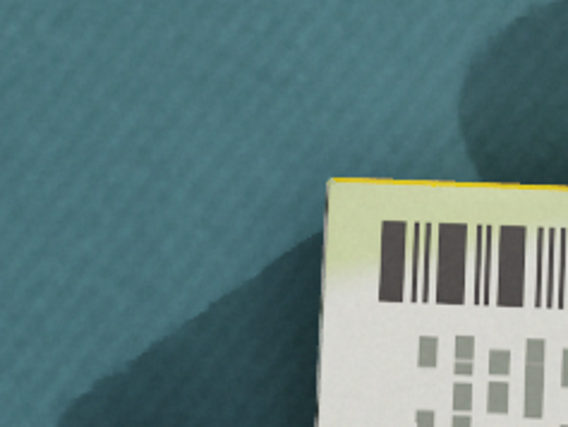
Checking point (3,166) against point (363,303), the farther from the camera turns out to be point (3,166).
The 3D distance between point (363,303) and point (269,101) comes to 54 millimetres.
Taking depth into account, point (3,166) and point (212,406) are 46 millimetres apart.
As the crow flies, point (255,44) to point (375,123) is 21 millimetres.
